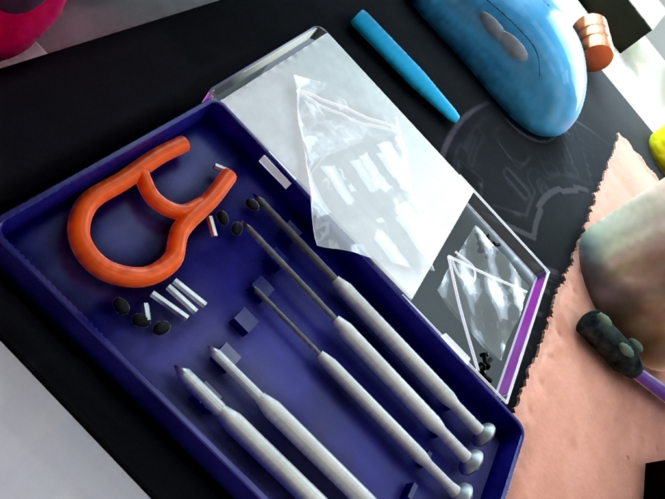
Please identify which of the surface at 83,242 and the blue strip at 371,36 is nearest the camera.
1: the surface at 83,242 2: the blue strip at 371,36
1

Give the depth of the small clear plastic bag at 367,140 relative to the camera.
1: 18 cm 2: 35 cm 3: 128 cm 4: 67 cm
1

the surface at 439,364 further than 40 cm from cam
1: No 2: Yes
1

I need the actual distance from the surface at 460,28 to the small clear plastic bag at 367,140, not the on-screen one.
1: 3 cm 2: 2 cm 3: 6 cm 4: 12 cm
4

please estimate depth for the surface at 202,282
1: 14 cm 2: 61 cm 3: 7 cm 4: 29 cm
1

